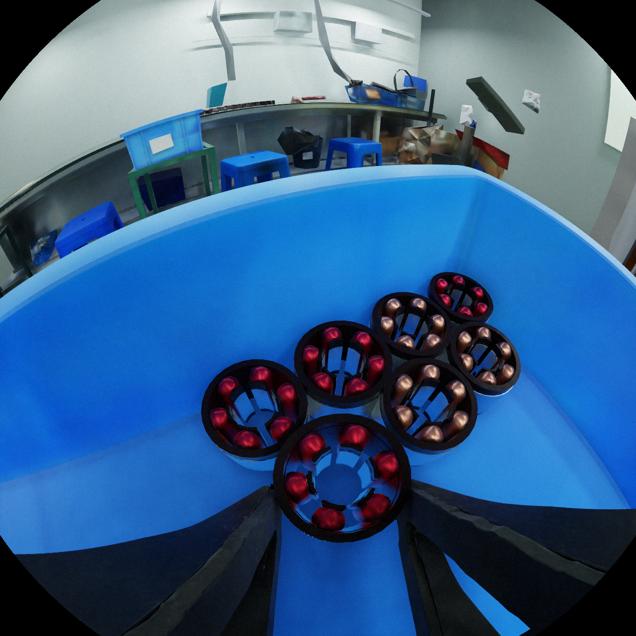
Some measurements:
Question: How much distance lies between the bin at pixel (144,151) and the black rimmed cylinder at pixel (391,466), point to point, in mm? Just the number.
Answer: 1118

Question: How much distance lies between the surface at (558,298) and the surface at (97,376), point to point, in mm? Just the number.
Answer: 181

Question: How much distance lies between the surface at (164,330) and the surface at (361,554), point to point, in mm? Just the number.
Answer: 97

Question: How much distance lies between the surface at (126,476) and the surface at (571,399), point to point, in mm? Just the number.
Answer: 209

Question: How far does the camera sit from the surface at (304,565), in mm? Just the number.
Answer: 61

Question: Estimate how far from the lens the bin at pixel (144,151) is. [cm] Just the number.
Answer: 69.2

